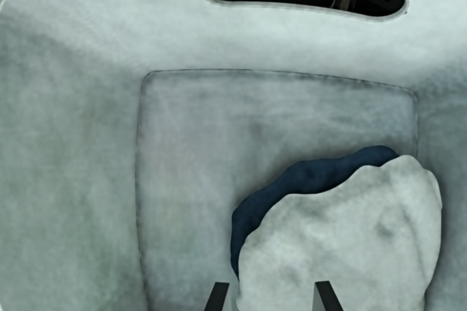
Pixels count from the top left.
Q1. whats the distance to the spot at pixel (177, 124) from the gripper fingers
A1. Close to 0.159 meters.

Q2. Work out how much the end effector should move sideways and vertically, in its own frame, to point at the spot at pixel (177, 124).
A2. To center the spot at pixel (177, 124) on the tool axis, the gripper moves 0.081 meters to the left and 0.095 meters up.

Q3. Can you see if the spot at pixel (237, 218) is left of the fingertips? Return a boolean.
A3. true

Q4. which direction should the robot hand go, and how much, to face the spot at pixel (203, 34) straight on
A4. Just 0.043 meters to the left and 0.145 meters up.

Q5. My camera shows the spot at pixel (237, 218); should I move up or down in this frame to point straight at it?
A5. Direction: up.

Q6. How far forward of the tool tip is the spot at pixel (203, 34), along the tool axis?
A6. Close to 0.036 meters.

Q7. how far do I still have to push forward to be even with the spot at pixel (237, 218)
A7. About 0.071 meters, forward only.

